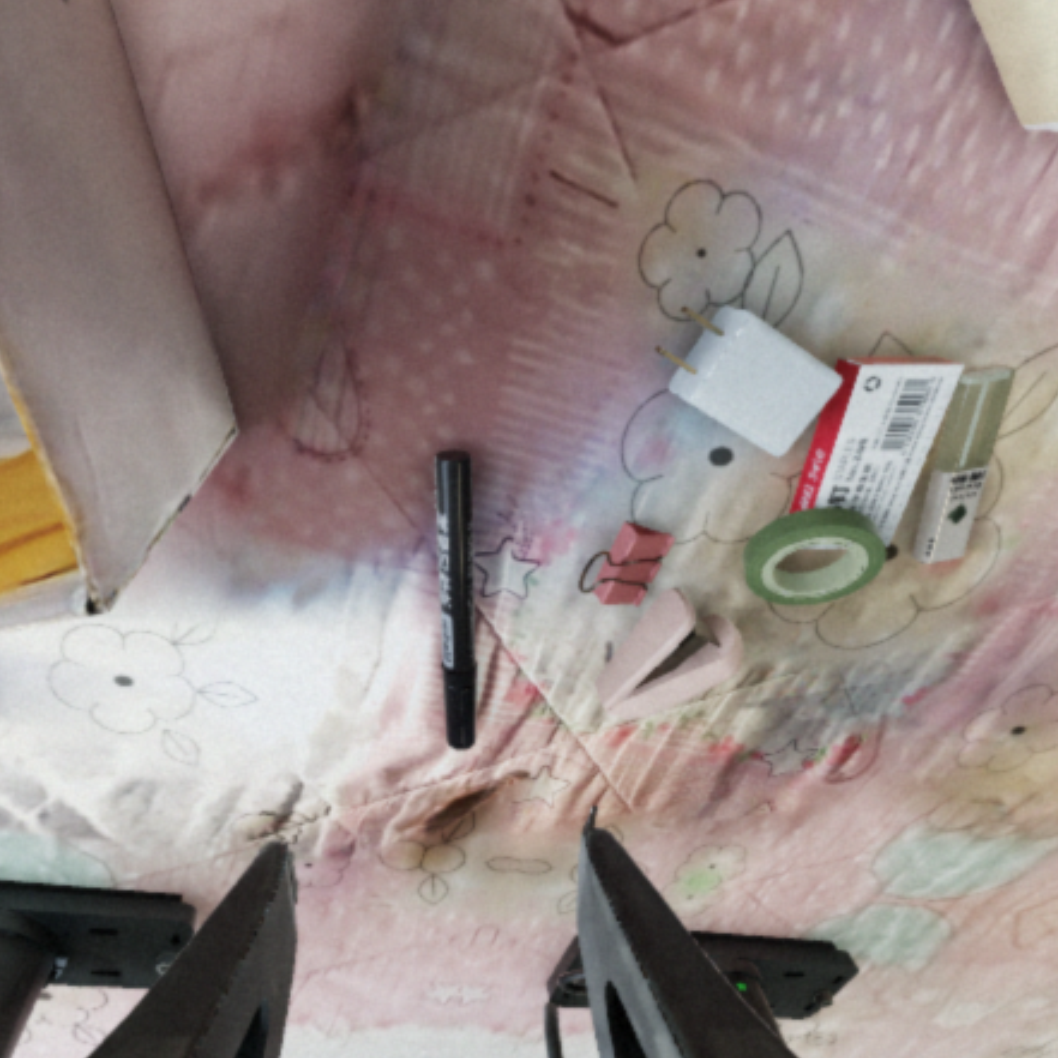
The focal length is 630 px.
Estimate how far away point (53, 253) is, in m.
0.107
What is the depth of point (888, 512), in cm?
24.0
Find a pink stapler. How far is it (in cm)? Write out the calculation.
Position in the image: (672, 668)
Edges: (633, 719), (712, 614)
Span in the image = √((712 − 633)² + (719 − 614)²) = 131 px
Physical span ≈ 5.7 cm
Depth = focal length × physical span / span in the image = 630 × 5.7 / 131 = 27.4 cm
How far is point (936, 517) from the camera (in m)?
0.250
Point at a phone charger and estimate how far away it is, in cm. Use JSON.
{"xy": [728, 377], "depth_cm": 20.2}
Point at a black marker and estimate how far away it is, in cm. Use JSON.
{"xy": [454, 533], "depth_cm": 23.1}
